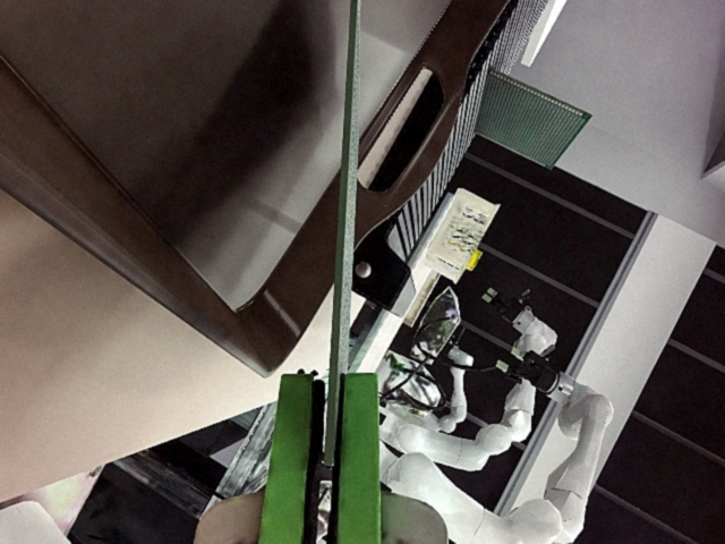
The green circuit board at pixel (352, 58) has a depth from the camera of 4.9 inches.
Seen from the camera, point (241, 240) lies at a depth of 7.7 inches.
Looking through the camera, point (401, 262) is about 13.5 inches away.
